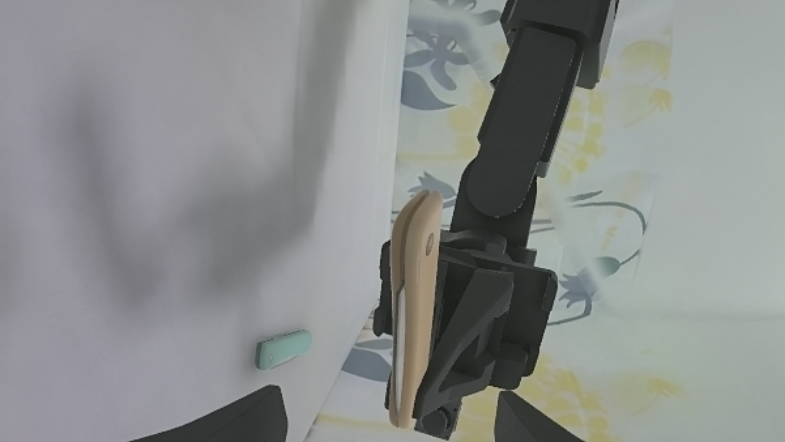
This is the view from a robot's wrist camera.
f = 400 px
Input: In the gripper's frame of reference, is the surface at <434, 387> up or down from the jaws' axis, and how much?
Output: In the end effector's frame, the vertical correction needed to align with the surface at <434, 387> is 1.3 in down.
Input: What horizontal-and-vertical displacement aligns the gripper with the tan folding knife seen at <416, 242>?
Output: 0.3 in to the right and 1.4 in up, roughly.
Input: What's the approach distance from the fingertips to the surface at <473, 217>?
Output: 8.1 in.
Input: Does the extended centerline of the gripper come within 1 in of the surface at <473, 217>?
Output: no
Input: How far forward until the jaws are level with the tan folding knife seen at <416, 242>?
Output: Roughly 0.9 in ahead of the tips.
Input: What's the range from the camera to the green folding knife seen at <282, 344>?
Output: Looks like 11.2 in.
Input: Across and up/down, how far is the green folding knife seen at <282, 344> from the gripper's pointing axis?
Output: Aligning the claw with the green folding knife seen at <282, 344> in the gripper's own frame takes 3.8 in to the left and 4.0 in down.
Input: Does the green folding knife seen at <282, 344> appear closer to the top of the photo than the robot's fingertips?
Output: Yes.
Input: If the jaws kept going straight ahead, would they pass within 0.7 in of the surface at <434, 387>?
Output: no
